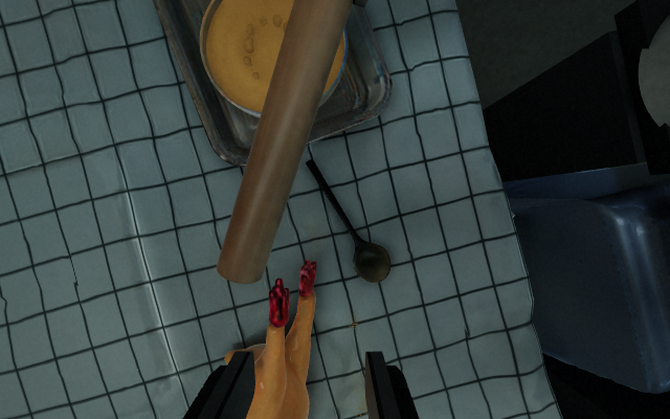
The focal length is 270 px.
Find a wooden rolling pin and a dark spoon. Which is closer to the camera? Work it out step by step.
Wooden rolling pin: at (278, 151), depth ~ 13.4 cm
Dark spoon: at (373, 259), depth ~ 27.2 cm
Depths: 13.4 < 27.2
Closer: wooden rolling pin
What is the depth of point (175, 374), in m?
0.269
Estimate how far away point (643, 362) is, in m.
0.342
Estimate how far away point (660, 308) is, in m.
0.327
